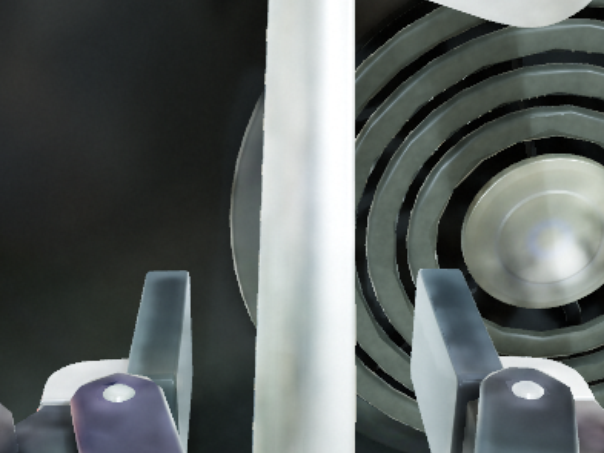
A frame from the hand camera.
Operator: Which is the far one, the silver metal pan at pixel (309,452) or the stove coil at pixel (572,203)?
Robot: stove coil
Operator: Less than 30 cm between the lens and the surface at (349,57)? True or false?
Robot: true
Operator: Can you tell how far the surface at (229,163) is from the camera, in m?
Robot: 0.290
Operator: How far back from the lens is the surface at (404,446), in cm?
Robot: 33.2
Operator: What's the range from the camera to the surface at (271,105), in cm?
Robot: 22.0
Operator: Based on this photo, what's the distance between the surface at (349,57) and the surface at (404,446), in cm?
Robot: 15.8
